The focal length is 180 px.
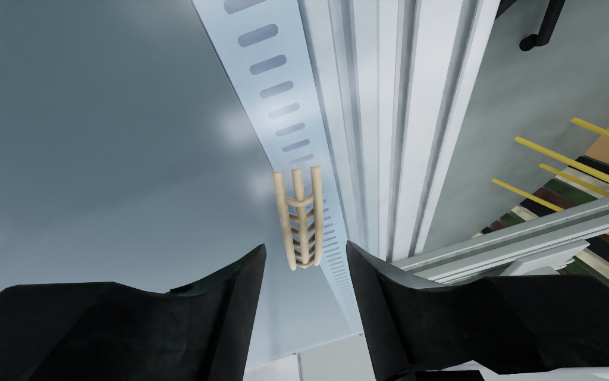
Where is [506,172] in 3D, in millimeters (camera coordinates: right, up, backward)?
(1522, 132, -1390)

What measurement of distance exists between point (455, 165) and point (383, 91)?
1509mm

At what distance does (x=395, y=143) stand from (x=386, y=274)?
95 millimetres

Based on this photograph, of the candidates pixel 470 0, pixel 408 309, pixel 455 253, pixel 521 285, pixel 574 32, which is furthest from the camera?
pixel 574 32

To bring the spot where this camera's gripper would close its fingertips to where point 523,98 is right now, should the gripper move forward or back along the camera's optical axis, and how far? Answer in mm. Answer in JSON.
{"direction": "forward", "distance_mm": 863}

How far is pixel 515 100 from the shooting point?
1002mm

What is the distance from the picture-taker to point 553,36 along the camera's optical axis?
82.5 centimetres

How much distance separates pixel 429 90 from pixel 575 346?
0.383ft

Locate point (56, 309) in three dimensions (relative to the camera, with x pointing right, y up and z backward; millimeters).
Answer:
(-40, -19, -30)

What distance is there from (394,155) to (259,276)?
13.3 cm

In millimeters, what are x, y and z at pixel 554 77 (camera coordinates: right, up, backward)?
(1294, 586, -954)

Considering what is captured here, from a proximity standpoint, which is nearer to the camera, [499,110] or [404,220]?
[404,220]

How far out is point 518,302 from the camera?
0.101ft

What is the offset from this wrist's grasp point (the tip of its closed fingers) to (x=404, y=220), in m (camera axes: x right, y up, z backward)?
(0.101, 0.009, -0.046)

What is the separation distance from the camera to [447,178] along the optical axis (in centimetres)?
131.5

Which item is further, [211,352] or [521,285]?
[211,352]

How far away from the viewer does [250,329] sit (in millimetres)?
107

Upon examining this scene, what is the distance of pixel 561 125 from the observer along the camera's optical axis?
3.875ft

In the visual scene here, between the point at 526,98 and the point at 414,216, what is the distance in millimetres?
1473

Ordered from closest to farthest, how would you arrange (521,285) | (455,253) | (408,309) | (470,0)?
(521,285), (408,309), (470,0), (455,253)

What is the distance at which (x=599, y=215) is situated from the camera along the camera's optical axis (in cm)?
22.4

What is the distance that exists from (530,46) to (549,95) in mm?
460

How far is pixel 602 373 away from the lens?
0.20 meters

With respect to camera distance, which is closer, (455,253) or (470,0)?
(470,0)

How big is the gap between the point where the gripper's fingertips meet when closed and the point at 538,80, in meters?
1.58

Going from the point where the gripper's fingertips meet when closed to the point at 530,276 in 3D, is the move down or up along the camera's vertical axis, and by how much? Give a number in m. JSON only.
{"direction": "up", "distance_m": 0.023}

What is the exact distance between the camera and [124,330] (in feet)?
0.12
